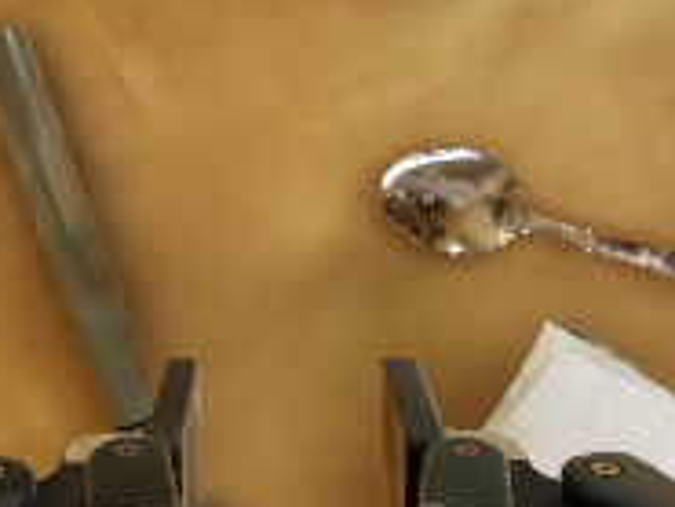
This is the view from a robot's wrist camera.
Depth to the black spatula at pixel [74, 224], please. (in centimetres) Somewhere near 33.2 centimetres.
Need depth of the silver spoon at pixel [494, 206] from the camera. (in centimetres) About 36.6 centimetres from the camera.
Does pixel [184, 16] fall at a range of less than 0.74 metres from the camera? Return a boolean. true
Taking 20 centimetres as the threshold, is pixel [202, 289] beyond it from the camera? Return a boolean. true
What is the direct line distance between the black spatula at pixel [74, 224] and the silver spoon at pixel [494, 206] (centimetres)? I get 16.4 centimetres.
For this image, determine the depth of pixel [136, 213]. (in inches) 14.1 inches or so.
